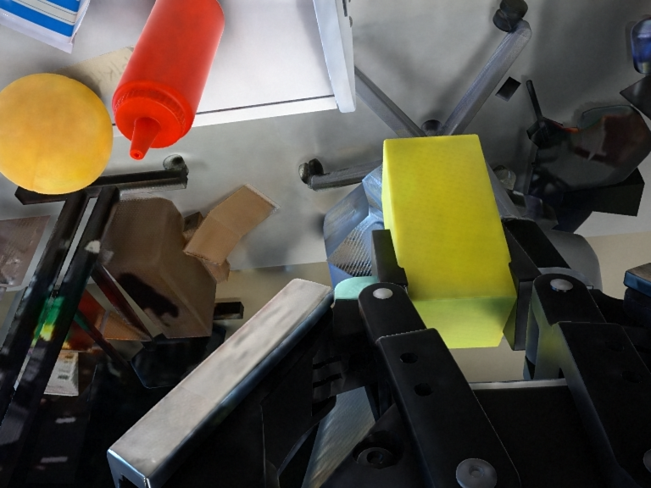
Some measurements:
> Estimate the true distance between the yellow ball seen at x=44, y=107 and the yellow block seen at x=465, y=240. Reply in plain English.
Approximately 9.6 in.
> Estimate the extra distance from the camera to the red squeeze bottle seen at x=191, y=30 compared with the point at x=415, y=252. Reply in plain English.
It's 4.4 in deeper.
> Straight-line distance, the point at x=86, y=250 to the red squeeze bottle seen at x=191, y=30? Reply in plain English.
That's roughly 47.1 in.
